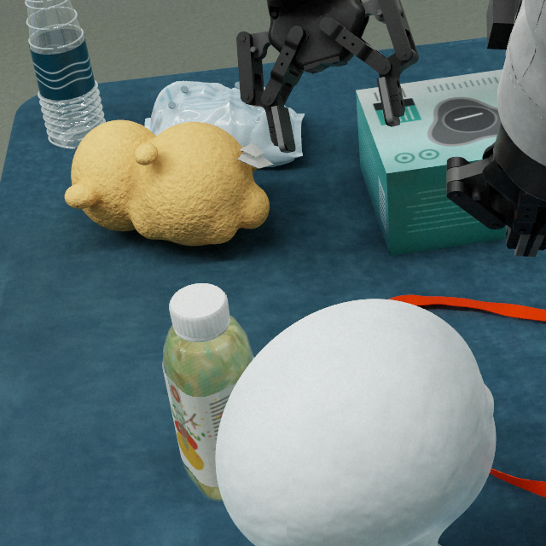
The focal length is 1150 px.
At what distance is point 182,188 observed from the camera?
3.507ft

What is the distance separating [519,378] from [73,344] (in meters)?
0.398

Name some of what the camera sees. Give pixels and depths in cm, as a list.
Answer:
- yellow plush toy (205, 188): 107.1 cm
- clear water bottle (68, 122): 129.5 cm
- orange lanyard (519, 313): 101.7 cm

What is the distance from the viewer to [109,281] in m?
1.116

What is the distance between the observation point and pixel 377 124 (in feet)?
3.669

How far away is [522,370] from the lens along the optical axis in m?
0.964

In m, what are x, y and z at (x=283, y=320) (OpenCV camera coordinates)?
(0.010, 0.043, 1.045)

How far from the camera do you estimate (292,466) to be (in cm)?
59.7

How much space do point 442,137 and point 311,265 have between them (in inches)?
6.82

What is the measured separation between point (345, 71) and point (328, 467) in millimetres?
888

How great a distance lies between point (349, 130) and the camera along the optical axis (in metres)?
1.297

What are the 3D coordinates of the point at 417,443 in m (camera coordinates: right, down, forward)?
(0.076, 0.090, 0.607)

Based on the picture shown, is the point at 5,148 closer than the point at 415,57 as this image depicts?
No

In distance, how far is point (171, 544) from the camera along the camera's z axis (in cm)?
85.3

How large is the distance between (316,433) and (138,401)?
0.407 m

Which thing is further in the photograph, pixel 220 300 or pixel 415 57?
pixel 415 57

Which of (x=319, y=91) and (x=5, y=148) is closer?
(x=319, y=91)

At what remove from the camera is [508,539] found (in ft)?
2.716
